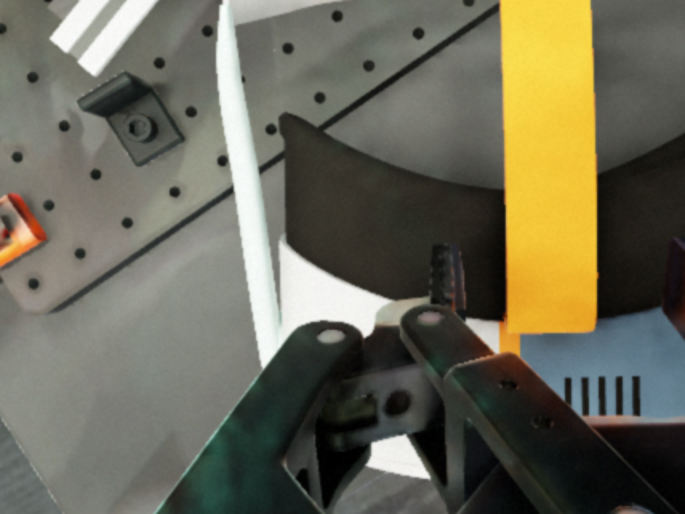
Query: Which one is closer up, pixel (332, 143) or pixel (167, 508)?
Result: Pixel (167, 508).
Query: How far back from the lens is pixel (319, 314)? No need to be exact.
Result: 0.20 meters.
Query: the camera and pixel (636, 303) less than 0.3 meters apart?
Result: Yes.
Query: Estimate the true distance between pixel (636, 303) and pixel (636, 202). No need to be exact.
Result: 0.03 meters.
